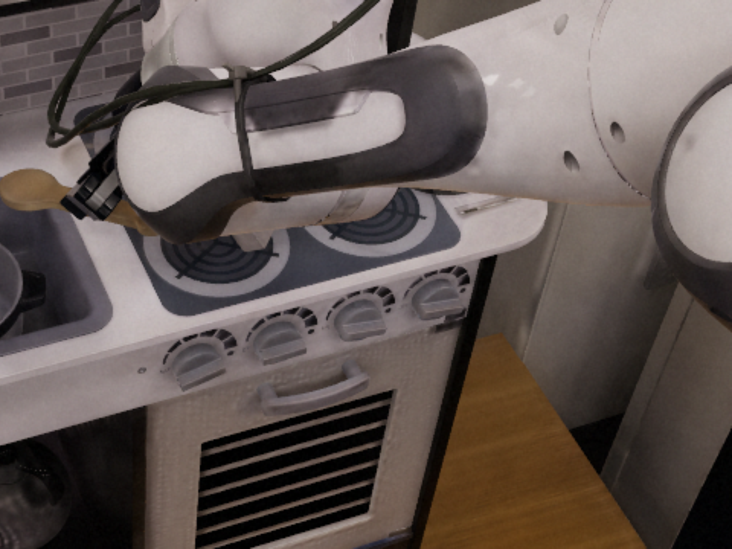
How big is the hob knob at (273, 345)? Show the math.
True size ≈ 4.0 cm
Endpoints: (256, 354), (300, 332)
Size in the image = √((300 − 256)² + (354 − 332)²) = 49 px
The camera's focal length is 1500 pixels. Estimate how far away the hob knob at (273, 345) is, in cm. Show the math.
Distance = focal length × true size ÷ size in the image = 1500 × 4.0 ÷ 49 = 122.4 cm
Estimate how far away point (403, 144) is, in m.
0.702
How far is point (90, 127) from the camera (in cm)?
87.7
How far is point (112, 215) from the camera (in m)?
1.120
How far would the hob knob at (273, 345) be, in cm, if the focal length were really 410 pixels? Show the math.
Distance = focal length × true size ÷ size in the image = 410 × 4.0 ÷ 49 = 33.5 cm
